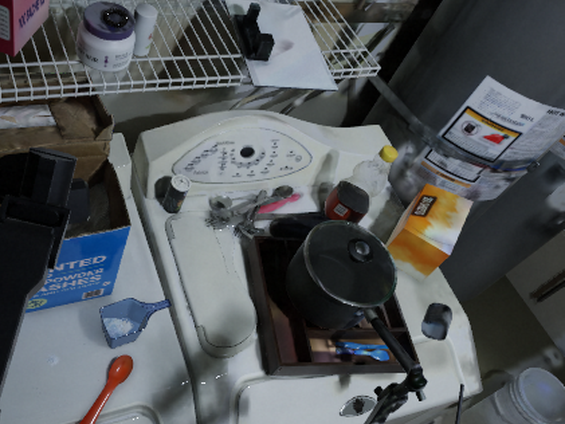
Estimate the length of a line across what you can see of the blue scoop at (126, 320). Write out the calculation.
Physical size ≈ 13.2 cm
Opposite edges: (102, 329), (171, 305)
Size in the image = √((171 − 102)² + (329 − 305)²) = 73 px
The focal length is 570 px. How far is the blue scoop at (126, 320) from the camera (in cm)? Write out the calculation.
Distance = focal length × physical size ÷ size in the image = 570 × 13.2 ÷ 73 = 103.1 cm
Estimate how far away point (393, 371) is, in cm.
115.8
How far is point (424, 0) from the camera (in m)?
1.673
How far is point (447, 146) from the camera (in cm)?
153.8
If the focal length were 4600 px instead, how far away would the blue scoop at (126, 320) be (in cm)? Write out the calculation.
Distance = focal length × physical size ÷ size in the image = 4600 × 13.2 ÷ 73 = 831.8 cm
